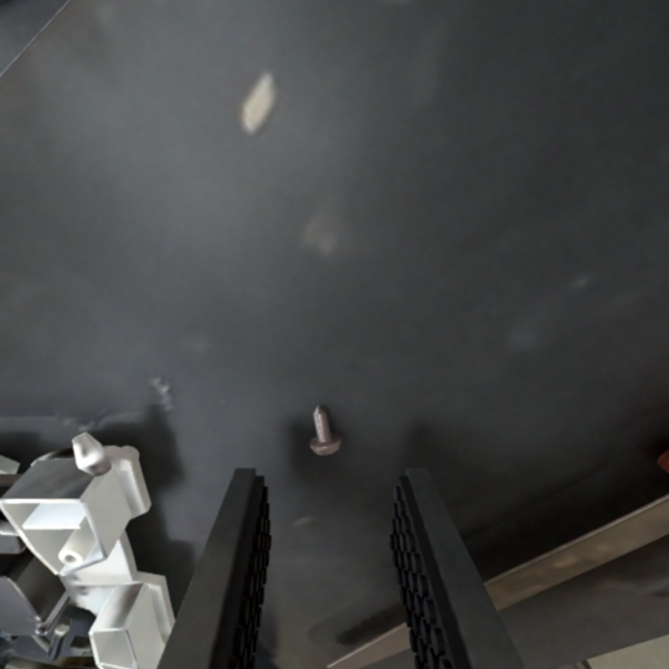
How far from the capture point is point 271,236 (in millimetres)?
84

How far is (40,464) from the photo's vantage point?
8.5 centimetres

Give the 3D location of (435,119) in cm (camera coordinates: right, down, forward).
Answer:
(2.1, -4.5, 7.6)

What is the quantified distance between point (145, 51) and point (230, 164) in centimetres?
2.5

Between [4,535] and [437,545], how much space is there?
4.04 inches

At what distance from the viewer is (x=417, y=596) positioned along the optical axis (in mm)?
60

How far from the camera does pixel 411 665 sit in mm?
161

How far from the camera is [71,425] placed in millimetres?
103

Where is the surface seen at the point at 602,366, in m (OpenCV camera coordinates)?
(0.074, 0.009, 0.102)

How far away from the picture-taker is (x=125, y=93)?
72 mm

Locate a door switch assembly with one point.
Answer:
(46, 569)

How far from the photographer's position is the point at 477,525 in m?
0.126

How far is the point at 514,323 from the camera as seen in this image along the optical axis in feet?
0.315

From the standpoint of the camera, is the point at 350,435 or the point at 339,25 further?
the point at 350,435

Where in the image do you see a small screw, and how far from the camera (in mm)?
(325, 444), 99 mm

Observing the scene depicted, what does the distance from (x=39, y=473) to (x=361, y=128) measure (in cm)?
11.0

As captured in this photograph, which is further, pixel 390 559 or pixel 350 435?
pixel 390 559

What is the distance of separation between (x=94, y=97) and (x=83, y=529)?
10.1 cm

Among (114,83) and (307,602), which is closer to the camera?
(114,83)
